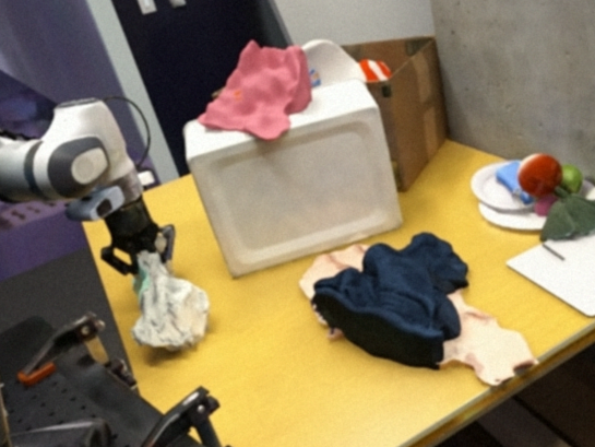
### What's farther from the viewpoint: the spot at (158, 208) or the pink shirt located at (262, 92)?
The spot at (158, 208), I'd say.

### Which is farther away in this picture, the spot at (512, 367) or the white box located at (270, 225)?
The more distant is the white box located at (270, 225).

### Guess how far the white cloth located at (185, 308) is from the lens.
Somewhere near 42.0 inches.

